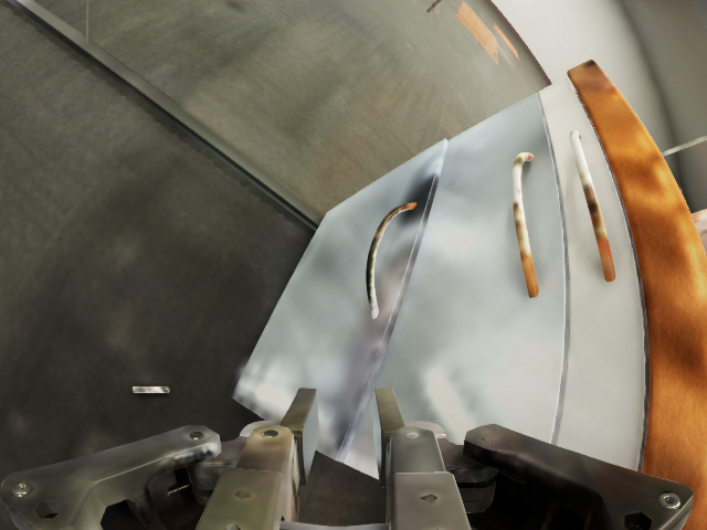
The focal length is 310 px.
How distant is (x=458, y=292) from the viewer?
21.1 cm

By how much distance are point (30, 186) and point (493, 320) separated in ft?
2.147

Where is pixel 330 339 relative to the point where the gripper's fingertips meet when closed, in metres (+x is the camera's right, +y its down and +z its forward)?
(-0.019, 0.015, 0.187)

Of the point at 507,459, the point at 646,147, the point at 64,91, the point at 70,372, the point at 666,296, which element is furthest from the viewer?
the point at 64,91

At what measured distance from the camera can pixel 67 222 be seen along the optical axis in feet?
1.115

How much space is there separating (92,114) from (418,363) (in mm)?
657

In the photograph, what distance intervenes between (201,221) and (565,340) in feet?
1.738

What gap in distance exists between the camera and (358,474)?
552mm

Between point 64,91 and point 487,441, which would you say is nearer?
point 487,441

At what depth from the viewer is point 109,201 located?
39.1 centimetres

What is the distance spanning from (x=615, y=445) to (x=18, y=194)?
28.13 inches

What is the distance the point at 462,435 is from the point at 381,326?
0.399 ft

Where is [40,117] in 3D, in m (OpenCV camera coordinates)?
(-0.575, -0.271, 0.306)

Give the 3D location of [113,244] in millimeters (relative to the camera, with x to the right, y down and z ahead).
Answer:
(-382, -32, 386)

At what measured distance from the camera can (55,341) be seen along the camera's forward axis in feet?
0.976

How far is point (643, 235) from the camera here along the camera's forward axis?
0.351 ft

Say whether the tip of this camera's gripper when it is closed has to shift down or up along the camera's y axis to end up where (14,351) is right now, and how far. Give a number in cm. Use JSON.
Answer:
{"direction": "down", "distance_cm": 7.1}

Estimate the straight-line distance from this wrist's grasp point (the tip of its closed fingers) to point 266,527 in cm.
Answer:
8.4

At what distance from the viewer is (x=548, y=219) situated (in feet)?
0.585

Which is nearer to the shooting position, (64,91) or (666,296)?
(666,296)

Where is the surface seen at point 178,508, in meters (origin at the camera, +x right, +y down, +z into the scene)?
(-0.047, 0.065, 0.055)

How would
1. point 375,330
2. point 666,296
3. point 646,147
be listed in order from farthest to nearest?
1. point 375,330
2. point 646,147
3. point 666,296

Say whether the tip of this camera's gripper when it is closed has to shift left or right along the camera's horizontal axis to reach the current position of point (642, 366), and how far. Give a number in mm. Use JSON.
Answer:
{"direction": "right", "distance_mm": 128}

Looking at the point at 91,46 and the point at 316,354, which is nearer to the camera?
the point at 316,354

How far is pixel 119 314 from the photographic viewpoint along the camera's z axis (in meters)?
0.375

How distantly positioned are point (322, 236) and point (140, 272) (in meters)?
0.314

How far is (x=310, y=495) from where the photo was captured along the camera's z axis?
48.0 centimetres
